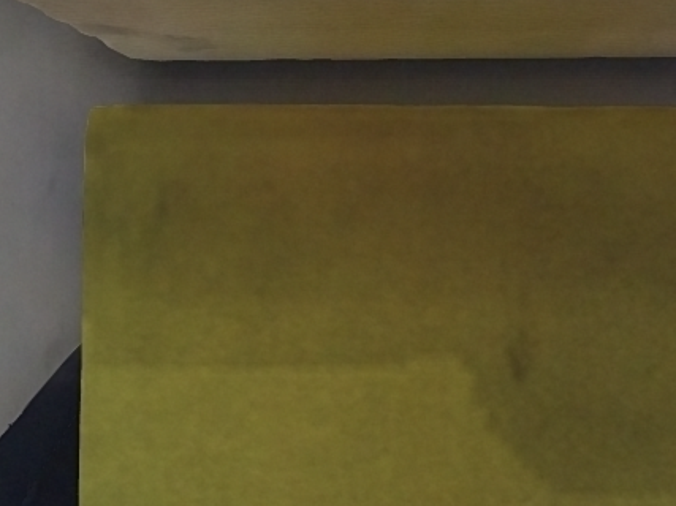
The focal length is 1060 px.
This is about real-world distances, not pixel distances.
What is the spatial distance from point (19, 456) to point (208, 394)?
0.071ft

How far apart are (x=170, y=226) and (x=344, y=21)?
1.43 inches

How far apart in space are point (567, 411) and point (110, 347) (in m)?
0.036

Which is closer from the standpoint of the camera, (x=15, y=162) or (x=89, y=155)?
(x=89, y=155)

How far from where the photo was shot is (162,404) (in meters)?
0.086

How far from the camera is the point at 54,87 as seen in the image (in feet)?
0.481

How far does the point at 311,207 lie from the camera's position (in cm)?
8.4

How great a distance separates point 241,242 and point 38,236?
7.1 centimetres

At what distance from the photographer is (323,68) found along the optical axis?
14.4cm

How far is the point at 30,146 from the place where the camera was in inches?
5.80

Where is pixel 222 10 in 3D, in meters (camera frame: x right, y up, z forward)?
(-0.011, 0.024, 0.104)

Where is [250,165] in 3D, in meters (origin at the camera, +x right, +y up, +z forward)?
(-0.007, 0.007, 0.084)

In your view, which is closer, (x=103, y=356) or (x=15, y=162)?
(x=103, y=356)

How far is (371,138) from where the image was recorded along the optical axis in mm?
83

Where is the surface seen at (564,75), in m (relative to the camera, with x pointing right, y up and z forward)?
(0.031, 0.024, 0.142)

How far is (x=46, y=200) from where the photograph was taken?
0.485 feet

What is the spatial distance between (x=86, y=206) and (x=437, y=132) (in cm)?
2.8

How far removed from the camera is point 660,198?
0.270 feet

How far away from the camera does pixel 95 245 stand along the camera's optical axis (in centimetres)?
8.6

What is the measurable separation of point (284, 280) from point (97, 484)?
2.2 cm
